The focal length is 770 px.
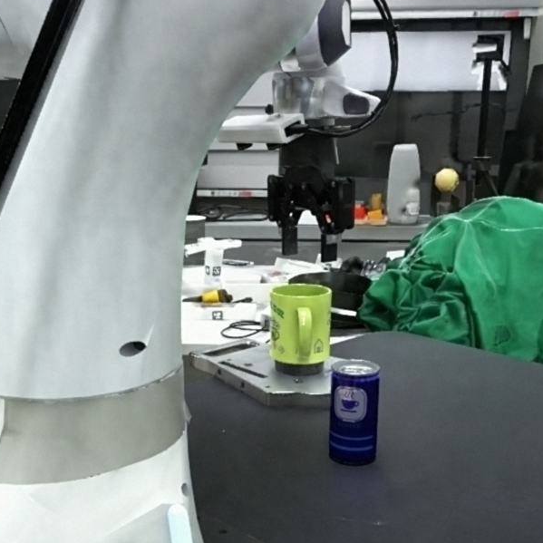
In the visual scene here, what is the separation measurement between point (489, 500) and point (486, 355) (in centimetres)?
50.7

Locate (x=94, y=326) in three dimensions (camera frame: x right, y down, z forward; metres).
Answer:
(-0.077, 0.024, 0.327)

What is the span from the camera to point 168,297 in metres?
0.356

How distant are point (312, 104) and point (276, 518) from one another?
0.472m

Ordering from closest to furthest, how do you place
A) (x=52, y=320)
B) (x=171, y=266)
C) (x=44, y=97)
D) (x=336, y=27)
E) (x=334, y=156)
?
1. (x=44, y=97)
2. (x=52, y=320)
3. (x=171, y=266)
4. (x=336, y=27)
5. (x=334, y=156)

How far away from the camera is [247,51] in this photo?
1.013 ft

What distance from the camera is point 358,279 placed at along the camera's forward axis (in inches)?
57.05

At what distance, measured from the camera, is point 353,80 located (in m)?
2.782

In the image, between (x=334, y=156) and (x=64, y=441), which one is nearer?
(x=64, y=441)

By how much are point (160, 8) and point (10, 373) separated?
0.538ft

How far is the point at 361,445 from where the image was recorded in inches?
32.14

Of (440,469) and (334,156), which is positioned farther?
(334,156)

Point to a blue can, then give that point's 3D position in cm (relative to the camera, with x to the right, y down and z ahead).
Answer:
[348, 395], at (8.1, 13.1, 80.7)

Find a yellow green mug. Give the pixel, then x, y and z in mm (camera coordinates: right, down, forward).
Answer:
[295,338], at (33, 91, 1037)

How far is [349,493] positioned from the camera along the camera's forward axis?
2.487ft

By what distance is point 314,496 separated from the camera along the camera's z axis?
0.751m

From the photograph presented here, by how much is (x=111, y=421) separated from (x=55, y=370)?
3.5 centimetres

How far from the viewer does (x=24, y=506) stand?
32.1 centimetres

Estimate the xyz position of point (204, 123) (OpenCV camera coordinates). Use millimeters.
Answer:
(-29, -63, 331)
